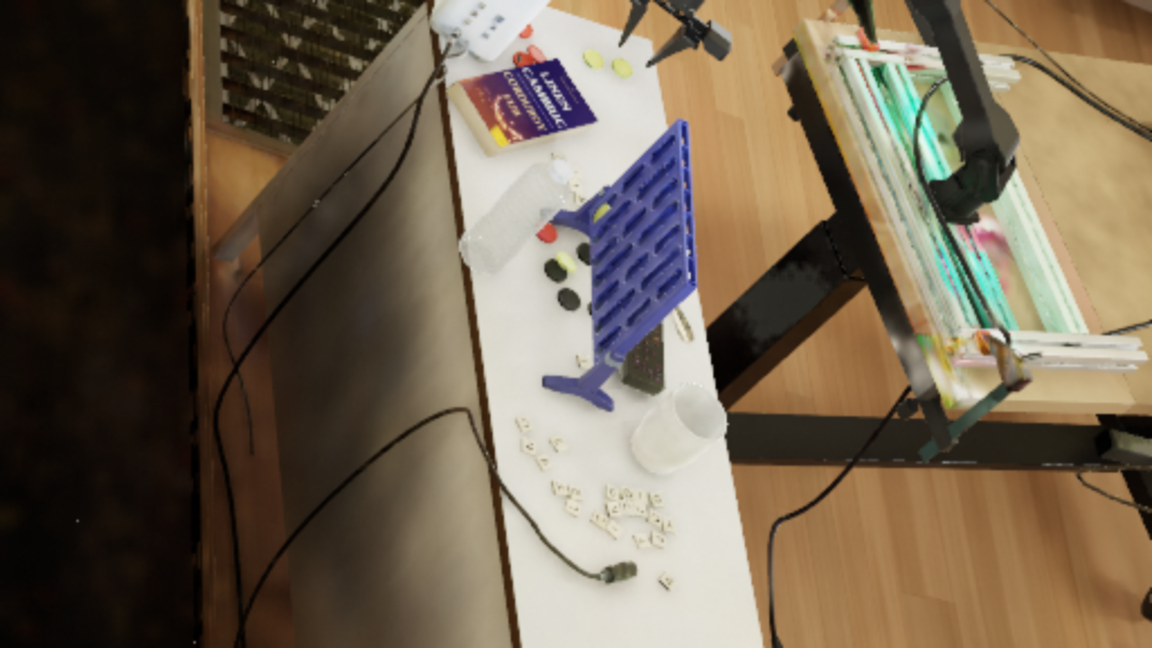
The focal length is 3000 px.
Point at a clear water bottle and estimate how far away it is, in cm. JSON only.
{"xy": [511, 212], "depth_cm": 356.6}
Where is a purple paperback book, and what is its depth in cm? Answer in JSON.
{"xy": [543, 95], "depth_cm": 385.5}
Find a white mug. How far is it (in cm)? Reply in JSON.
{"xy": [676, 442], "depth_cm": 357.4}
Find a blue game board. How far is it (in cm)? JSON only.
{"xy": [653, 250], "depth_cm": 357.0}
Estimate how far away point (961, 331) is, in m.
3.893
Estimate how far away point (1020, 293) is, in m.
4.075
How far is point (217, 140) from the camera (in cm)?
442.1
